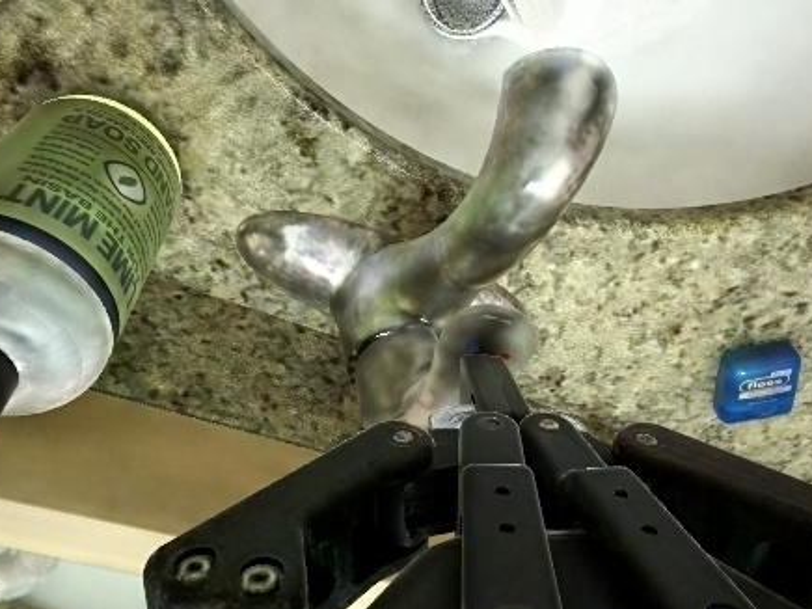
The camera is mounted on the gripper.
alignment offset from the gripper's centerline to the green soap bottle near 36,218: 12.9 cm left; 4.1 cm up
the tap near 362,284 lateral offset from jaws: 3.5 cm left
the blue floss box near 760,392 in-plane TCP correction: 18.7 cm right; 8.1 cm down
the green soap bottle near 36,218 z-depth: 18.5 cm
